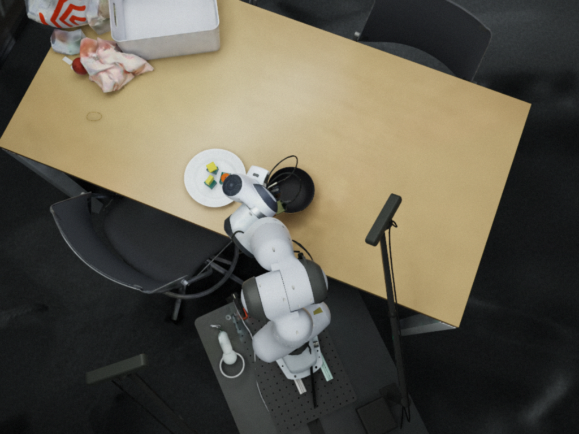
Input: What is the distance between the camera and the chair at pixel <165, 254>, in metres? Answer in JSON.
Output: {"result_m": 2.27}
Input: checking depth order, the spot at <504, 429> or the spot at <199, 64> nearer the camera? Answer in JSON.
Output: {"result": "spot at <199, 64>"}
Input: What's the straight distance from the pale pink crumpled cloth at pixel <113, 63> over to the spot at <504, 429>, in metres? Answer in JSON.
Output: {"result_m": 2.51}
Input: From where this photo was taken, how far away is the pale pink crumpled cloth at pixel <113, 63>, in metres? Answer in JSON.
Output: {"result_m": 2.14}
Input: Please verify whether the lens is less than 1 m from the controller at pixel <227, 356>. Answer in JSON.
Output: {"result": false}
Input: Let me know whether the spot at <146, 424> is farther from the camera than 2 m. Answer in JSON.
Output: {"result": true}
